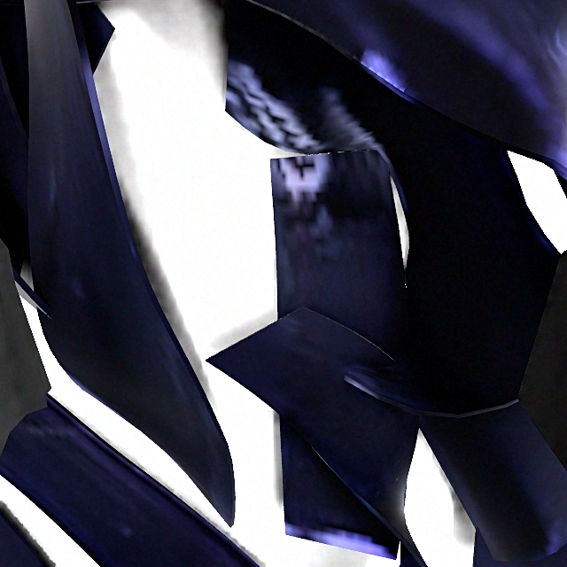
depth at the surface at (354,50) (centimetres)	7.2
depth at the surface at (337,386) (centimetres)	14.8
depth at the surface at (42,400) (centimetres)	6.9
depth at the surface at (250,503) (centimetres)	18.3
